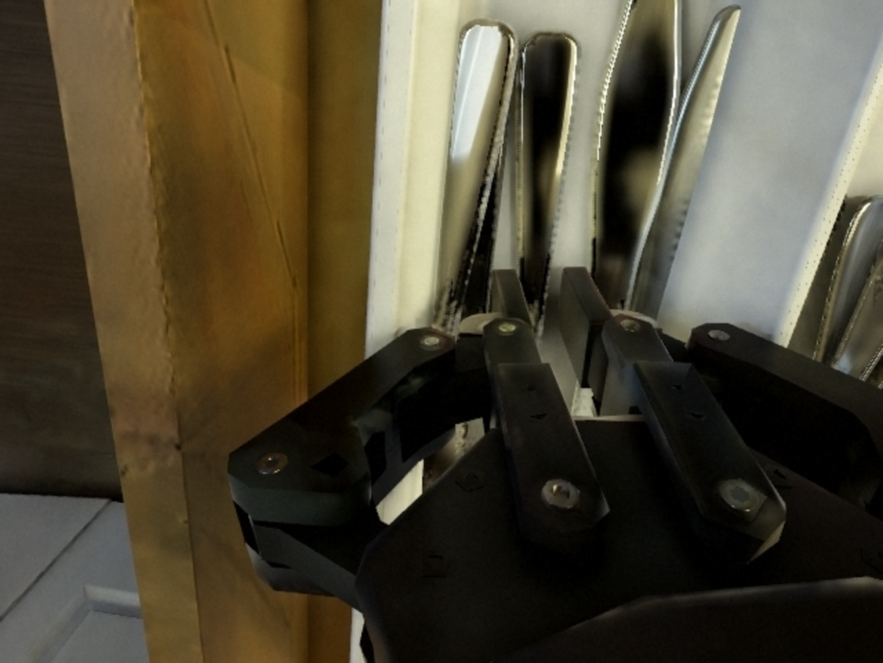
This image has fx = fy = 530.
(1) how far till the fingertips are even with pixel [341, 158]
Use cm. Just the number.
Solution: 1.5
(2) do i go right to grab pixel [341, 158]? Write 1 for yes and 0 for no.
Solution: 0
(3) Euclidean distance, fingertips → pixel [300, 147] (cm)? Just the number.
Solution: 8.6
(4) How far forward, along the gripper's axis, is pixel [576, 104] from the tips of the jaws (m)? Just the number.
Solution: 0.008
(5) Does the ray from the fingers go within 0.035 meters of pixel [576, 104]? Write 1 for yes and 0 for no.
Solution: 0
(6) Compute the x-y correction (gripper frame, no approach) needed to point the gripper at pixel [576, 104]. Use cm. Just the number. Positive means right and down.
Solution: [0.7, -5.6]
